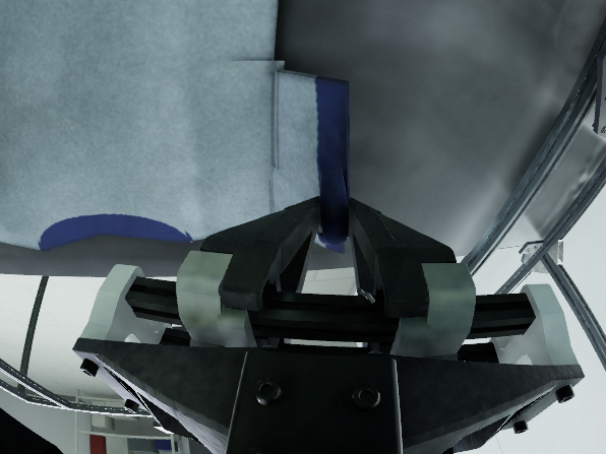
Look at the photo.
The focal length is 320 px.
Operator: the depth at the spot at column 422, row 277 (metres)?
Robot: Approximately 0.080 metres.
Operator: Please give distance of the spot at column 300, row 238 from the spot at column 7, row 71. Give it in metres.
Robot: Approximately 0.210 metres.
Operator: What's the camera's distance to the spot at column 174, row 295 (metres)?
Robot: Approximately 0.094 metres.
